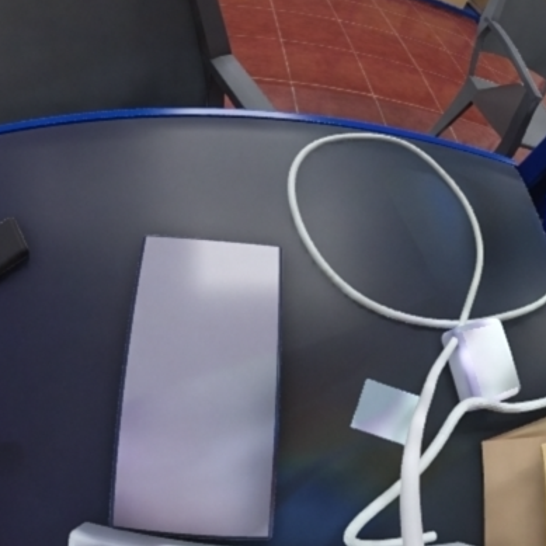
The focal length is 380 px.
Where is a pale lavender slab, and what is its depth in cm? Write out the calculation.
Location: (211, 305)
Opposite edges: (120, 382), (279, 393)
Size in the image = sqrt((279 - 120)^2 + (393 - 382)^2) = 159 px
Real size ≈ 8.3 cm
Depth = focal length * real size / size in the image = 380 * 8.3 / 159 = 19.8 cm
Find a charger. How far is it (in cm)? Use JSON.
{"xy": [487, 374], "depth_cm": 19.3}
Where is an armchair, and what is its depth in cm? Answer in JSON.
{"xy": [510, 13], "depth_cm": 72.5}
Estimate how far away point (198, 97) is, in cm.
58.5
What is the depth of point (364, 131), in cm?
27.8
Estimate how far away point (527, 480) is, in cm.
16.4
